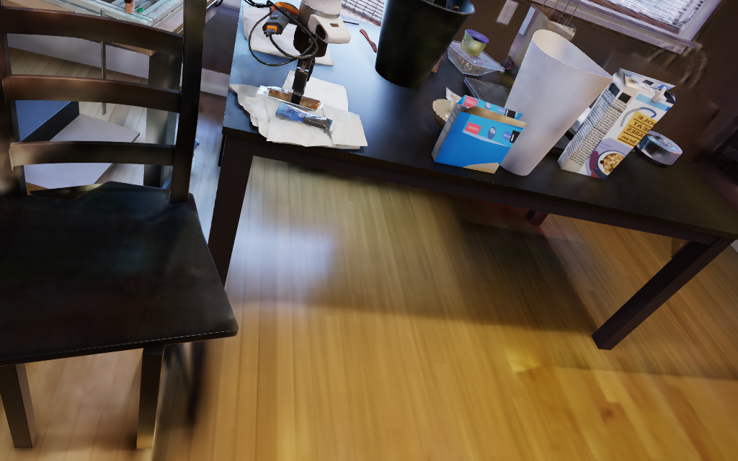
Operator: Along the viewing direction, how far away is the black chair seen at (x=108, y=243)?
Robot: Approx. 1.11 m.
Operator: Measure how far the blue snack box seen at (x=481, y=147) and the tall white container seen at (x=564, y=91) are from each other.
Robot: Approx. 0.23 m.
Operator: Depth estimate for the tall white container seen at (x=564, y=91), please.
Robot: Approx. 1.16 m.
Operator: From where this photo was taken, how far away is the blue snack box seen at (x=481, y=147)?
Robot: Approx. 1.24 m.
